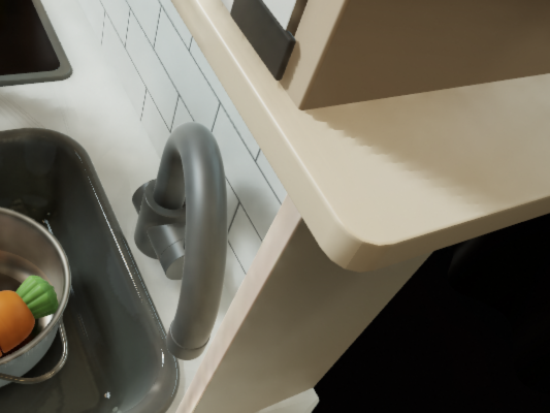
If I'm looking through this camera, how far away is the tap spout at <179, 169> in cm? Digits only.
35.8
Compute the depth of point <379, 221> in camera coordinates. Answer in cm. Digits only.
12.3
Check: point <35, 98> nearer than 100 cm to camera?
yes
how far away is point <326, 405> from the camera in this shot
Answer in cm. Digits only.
99.4
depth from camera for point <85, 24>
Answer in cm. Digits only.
55.7
